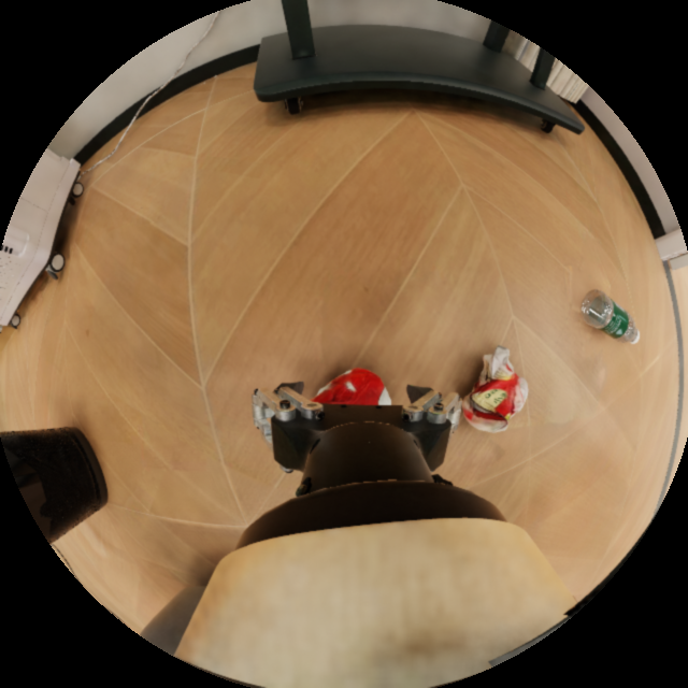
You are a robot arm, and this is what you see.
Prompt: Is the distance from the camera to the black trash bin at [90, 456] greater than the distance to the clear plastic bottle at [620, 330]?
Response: yes

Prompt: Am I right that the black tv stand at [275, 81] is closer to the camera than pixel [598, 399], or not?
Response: yes

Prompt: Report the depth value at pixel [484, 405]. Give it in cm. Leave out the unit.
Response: 20.7

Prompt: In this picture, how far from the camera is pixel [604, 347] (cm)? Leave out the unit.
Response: 25.1

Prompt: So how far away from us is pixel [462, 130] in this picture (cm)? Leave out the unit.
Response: 28.0

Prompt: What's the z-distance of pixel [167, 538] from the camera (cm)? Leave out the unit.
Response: 25.1

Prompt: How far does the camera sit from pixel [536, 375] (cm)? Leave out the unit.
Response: 25.4

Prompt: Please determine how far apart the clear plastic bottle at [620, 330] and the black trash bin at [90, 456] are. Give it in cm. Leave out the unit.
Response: 94.4

